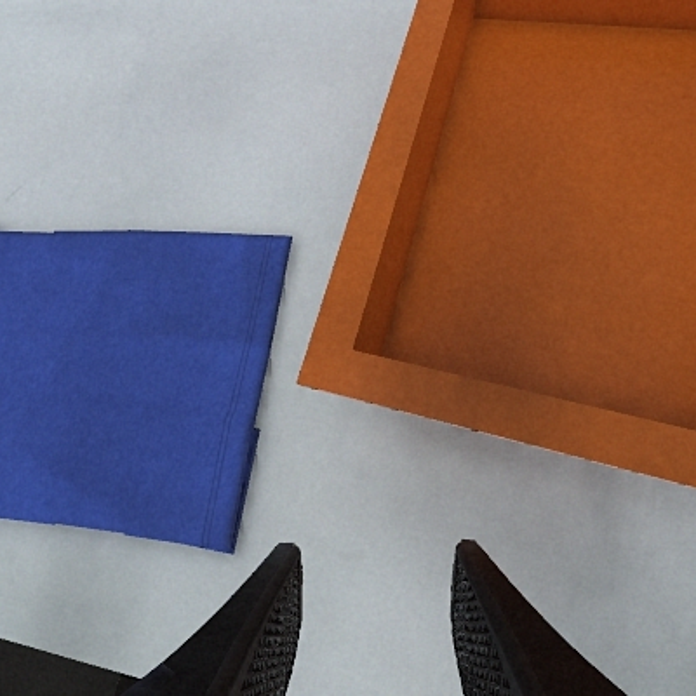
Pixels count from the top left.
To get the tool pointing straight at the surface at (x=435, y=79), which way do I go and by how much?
0.03 m right / 0.19 m up
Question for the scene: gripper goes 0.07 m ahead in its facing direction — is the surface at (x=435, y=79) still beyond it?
Yes
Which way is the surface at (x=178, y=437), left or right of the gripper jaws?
Left
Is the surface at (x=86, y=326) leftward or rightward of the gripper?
Left
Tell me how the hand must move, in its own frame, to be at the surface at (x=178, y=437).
0.13 m left / 0.03 m down / 0.17 m forward
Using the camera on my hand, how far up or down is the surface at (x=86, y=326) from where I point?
0.03 m up
